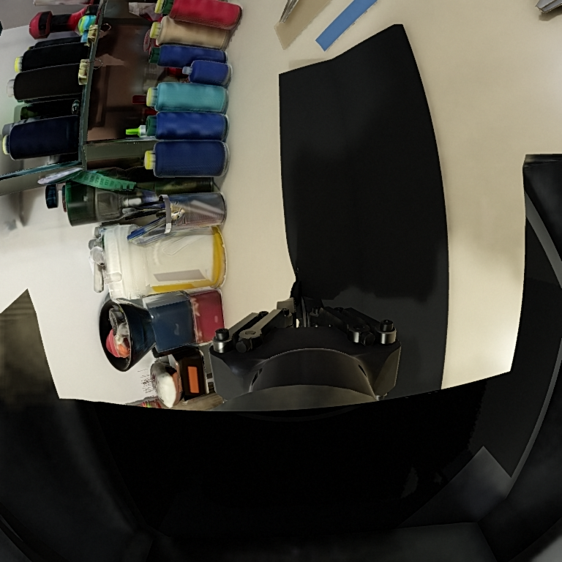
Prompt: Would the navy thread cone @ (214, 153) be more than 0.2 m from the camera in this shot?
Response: yes

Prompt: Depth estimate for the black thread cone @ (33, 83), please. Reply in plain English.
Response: The image puts the black thread cone @ (33, 83) at a depth of 0.200 m.

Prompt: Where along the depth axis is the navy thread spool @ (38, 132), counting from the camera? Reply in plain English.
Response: The image puts the navy thread spool @ (38, 132) at a depth of 0.232 m.

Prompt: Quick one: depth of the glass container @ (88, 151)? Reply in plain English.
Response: The glass container @ (88, 151) has a depth from the camera of 0.315 m.

